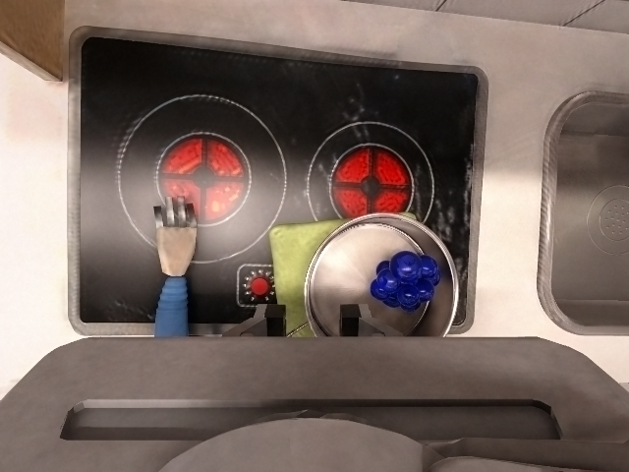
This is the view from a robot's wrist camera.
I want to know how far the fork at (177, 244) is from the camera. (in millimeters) 252 mm
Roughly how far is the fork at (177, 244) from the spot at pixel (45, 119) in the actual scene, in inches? 4.5 in
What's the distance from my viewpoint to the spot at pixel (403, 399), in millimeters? 119 mm
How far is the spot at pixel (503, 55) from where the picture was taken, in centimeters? 28.5 cm
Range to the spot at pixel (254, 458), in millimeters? 69 mm
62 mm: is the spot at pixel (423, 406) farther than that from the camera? Yes
